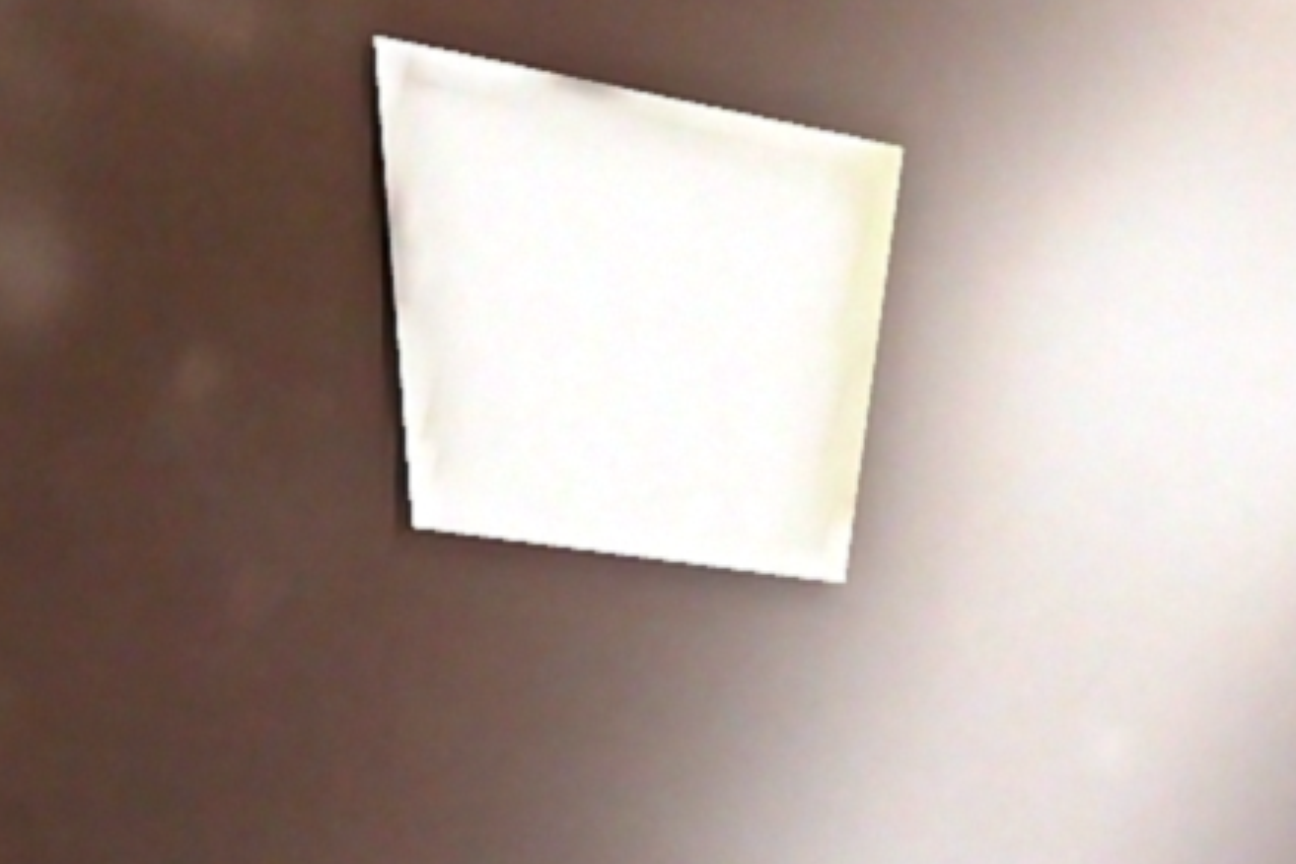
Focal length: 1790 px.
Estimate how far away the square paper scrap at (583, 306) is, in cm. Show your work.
Real size: about 6.4 cm
Opposite edges: (394, 281), (875, 346)
Size in the image = sqrt((875 - 394)^2 + (346 - 281)^2) = 485 px
Depth = focal length * real size / size in the image = 1790 * 6.4 / 485 = 23.6 cm
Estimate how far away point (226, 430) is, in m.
0.236
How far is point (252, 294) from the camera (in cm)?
23.6
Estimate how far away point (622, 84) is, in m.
0.238
